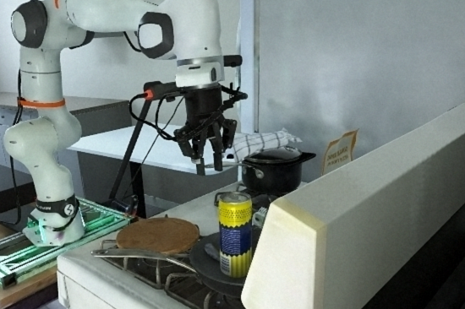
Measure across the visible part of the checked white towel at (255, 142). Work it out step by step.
True size ≈ 17.2 cm
Opposite edges: (232, 151), (288, 132)
Size in the image = √((288 - 232)² + (151 - 132)²) = 59 px
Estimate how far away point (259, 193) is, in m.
1.156
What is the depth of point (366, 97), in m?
1.120
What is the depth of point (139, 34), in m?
0.822
